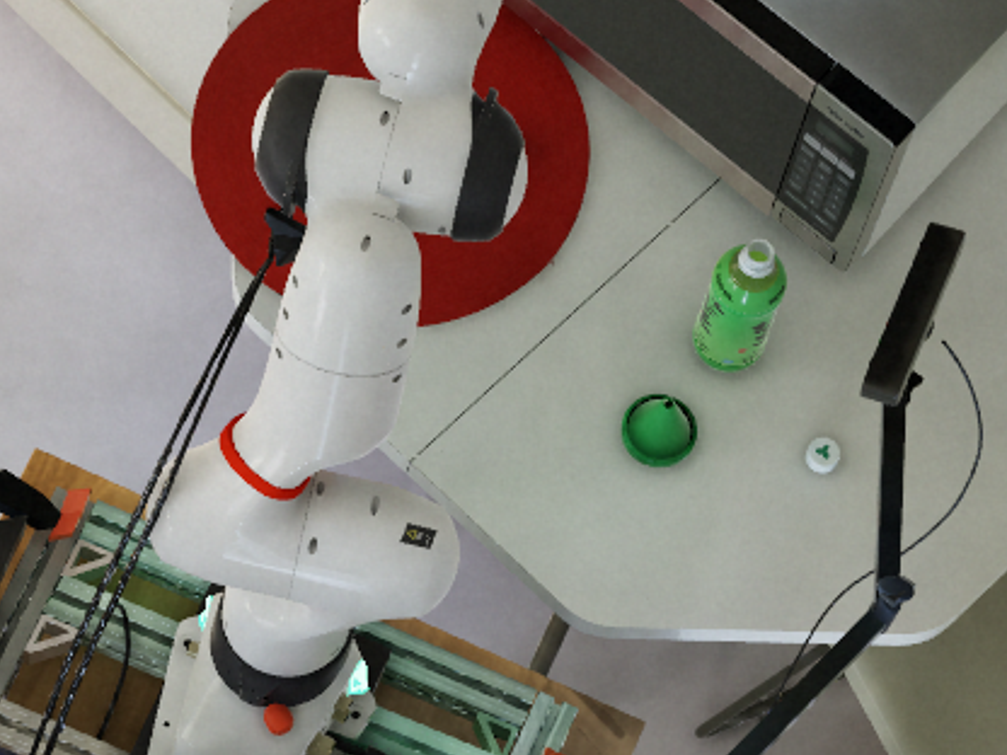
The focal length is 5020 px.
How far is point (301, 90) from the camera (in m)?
3.945
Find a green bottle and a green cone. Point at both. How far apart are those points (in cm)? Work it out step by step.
Green bottle: pixel (734, 349), depth ≈ 456.2 cm
Green cone: pixel (662, 429), depth ≈ 454.7 cm
Difference in the image plane ≈ 9.9 cm
Depth difference = 456.2 − 454.7 = 1.5 cm
Straight-line distance = √(difference in the image plane² + depth difference²) = √(9.9² + 1.5²) = 10.0 cm
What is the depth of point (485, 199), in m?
3.932
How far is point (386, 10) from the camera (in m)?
3.922
